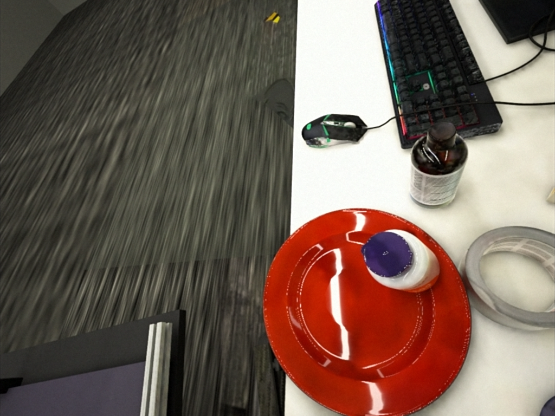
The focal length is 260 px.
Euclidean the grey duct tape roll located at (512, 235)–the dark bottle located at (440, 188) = 8.6 centimeters.
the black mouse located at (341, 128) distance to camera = 47.9 centimeters.
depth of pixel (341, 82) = 56.7 centimeters.
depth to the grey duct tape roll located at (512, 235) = 28.4 centimeters.
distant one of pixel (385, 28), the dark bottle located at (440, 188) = Pixel (385, 28).
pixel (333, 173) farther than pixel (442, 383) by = 19.7 centimeters.
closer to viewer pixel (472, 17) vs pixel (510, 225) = Pixel (510, 225).
